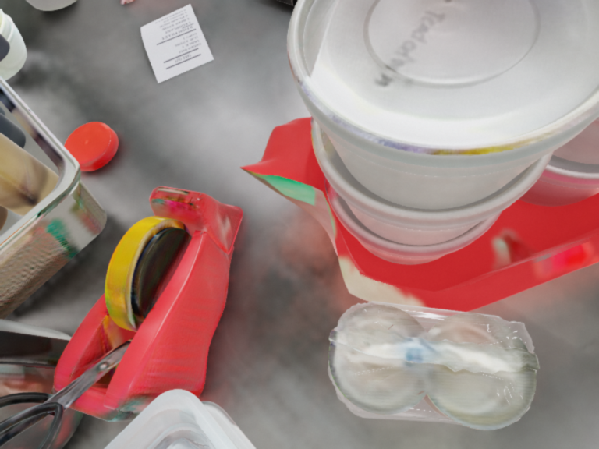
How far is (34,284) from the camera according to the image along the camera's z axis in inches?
16.24

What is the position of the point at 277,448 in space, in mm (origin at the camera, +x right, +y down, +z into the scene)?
(-18, 184, 325)

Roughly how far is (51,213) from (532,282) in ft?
1.323

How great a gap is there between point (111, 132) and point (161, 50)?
0.136 metres

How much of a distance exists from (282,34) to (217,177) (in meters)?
0.218

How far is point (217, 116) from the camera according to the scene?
47.7 centimetres

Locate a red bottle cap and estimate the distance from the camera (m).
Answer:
[104, 144], 0.470 m

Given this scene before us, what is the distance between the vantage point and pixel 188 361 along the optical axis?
0.329 metres

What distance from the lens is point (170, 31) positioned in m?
0.535

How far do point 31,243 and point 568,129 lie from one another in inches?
16.26

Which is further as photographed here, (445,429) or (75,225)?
(75,225)

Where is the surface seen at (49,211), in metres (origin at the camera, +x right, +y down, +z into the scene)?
(-0.218, -0.011, 0.346)

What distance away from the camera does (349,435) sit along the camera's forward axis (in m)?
0.319

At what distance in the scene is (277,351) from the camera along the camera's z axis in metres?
0.355

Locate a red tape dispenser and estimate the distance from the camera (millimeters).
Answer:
[187,242], 341 millimeters

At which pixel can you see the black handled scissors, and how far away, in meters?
[47, 400], 0.266 meters

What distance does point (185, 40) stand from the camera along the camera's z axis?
0.526 meters

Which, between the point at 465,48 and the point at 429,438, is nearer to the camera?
the point at 465,48

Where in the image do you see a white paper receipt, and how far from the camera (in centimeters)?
(164, 44), 52.8 centimeters

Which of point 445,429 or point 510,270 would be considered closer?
point 510,270

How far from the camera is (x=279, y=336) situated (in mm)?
360
